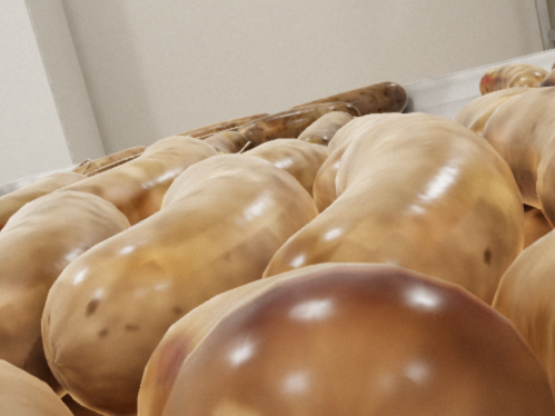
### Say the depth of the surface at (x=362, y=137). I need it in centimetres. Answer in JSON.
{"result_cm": 21.6}

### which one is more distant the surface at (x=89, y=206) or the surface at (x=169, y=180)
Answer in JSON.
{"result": "surface at (x=169, y=180)"}

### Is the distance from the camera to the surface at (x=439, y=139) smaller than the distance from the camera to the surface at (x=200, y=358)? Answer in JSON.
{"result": false}

